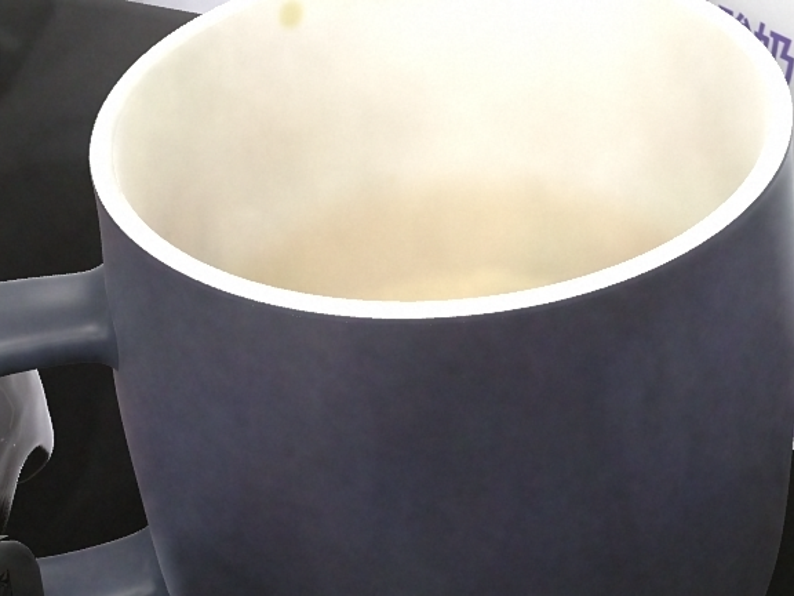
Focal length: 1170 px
Measured against the claw, pixel (603,197) lies right.
To aim the arm at pixel (483,65), jog it 0.2 centimetres to the left and 4.5 centimetres up.
Along the gripper's pointing direction, pixel (483,65) lies ahead of the fingertips by 7.1 centimetres.
The approach-axis offset between the TCP and pixel (603,197) is 7.4 centimetres.
Lining my fingers up with pixel (55,396) takes a sideways move of 8.5 centimetres to the left.
